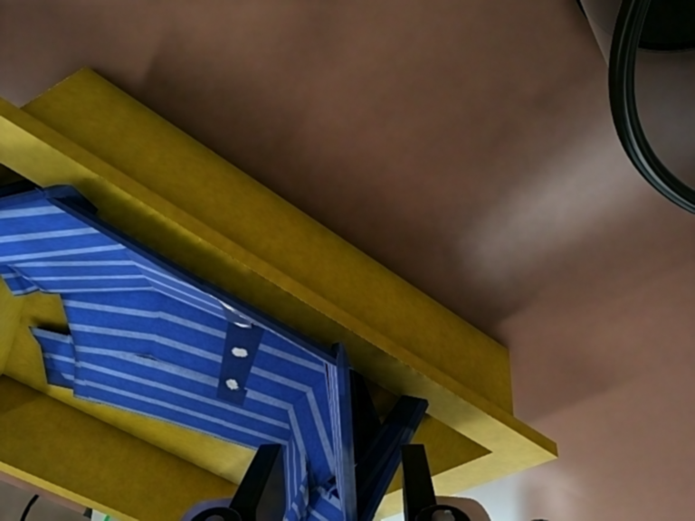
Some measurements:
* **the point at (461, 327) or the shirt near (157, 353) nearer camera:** The point at (461, 327).
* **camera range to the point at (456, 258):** 260 millimeters.
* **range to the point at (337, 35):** 197 millimeters.
